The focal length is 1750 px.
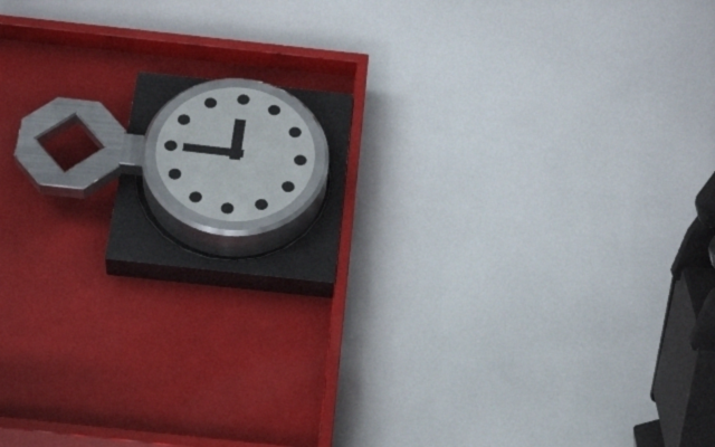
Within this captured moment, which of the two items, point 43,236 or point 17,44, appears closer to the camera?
point 43,236

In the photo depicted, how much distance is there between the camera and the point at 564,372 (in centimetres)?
43.4

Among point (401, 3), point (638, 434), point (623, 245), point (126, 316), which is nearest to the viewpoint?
point (638, 434)

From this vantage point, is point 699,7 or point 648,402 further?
point 699,7

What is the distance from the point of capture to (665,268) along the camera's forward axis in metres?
0.451

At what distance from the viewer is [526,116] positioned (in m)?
0.472

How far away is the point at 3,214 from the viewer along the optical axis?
43.6cm

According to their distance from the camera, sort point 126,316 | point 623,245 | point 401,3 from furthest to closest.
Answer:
point 401,3 → point 623,245 → point 126,316

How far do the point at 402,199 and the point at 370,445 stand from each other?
0.070 m

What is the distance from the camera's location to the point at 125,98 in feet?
1.496

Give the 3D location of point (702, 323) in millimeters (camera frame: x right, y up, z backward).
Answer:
(62, -18, -312)

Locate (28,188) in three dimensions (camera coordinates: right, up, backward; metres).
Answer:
(-0.083, 0.009, -0.440)

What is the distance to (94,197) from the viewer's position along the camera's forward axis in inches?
17.33

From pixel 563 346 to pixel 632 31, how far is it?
0.102 m

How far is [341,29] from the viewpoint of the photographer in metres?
0.483

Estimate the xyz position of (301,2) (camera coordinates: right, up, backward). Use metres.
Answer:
(-0.016, 0.061, -0.487)

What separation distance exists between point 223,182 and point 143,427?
0.062 metres

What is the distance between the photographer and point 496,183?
46.1cm

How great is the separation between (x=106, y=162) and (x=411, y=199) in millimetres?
81

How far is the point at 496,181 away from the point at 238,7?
8.8cm

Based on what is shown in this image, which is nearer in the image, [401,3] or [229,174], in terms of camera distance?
[229,174]

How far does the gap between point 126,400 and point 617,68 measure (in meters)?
0.167

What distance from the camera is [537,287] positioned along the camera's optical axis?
44.6cm
